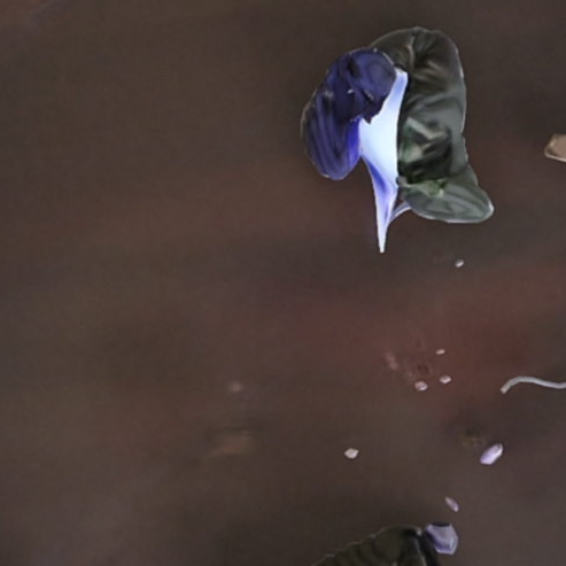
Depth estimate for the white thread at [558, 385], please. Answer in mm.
190 millimeters
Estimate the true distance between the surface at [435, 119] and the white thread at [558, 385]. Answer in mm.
70 millimeters
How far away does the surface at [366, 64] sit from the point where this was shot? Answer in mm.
167 millimeters
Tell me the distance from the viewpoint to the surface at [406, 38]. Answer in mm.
179 millimeters
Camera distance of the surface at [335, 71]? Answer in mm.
171 millimeters
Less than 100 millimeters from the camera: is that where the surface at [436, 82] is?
No
